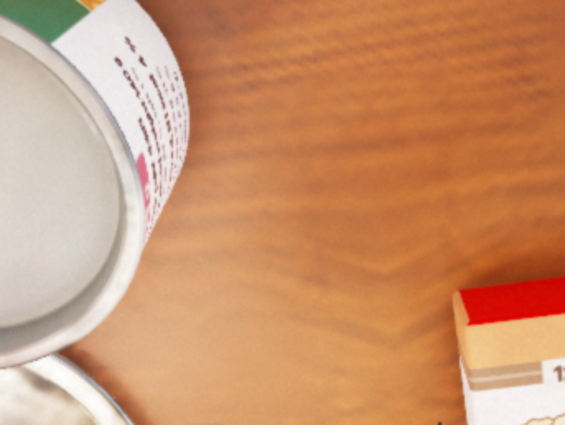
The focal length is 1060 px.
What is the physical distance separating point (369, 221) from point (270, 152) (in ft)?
0.09

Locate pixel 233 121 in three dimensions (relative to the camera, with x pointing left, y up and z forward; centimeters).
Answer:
(1.0, 1.9, 23.0)

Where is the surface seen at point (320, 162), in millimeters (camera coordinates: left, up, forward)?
(-8, 11, 232)

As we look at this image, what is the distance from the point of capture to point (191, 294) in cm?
24.5

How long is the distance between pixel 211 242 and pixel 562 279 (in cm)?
7.9

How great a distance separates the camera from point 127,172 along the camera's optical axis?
0.577 feet

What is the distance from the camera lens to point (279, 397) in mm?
253

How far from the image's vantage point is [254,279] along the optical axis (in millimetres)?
243

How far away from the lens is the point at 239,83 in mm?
227

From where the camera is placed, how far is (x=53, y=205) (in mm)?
187

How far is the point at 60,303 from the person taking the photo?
0.637 feet

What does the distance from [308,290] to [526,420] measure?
2.25 inches

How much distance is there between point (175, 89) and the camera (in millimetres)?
217

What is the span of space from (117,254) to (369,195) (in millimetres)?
70

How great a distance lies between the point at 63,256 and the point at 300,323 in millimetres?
72

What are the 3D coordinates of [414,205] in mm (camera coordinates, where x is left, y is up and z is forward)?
(-29, 2, 233)

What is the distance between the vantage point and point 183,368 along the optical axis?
252 mm
